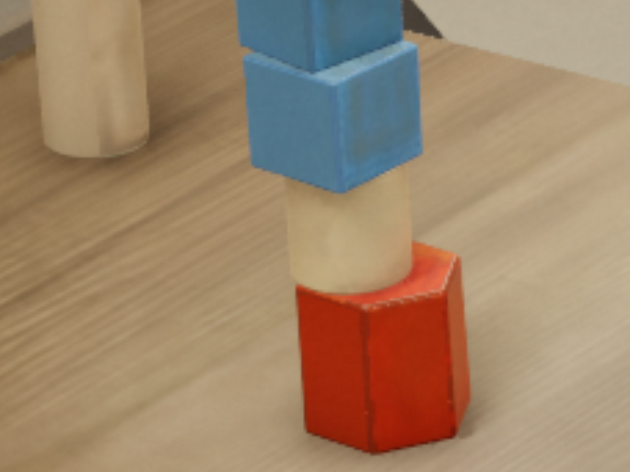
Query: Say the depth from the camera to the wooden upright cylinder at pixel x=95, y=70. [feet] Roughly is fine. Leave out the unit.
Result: 5
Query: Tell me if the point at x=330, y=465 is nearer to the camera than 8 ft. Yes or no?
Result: Yes.
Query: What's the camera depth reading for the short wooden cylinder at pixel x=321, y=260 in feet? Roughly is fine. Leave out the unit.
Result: 4
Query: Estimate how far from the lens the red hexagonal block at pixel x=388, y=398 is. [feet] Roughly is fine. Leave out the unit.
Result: 4
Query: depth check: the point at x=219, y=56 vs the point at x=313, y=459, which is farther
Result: point at x=219, y=56
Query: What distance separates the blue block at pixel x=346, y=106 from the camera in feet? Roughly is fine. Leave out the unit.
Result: 4
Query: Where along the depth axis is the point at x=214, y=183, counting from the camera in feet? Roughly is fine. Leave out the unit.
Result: 5
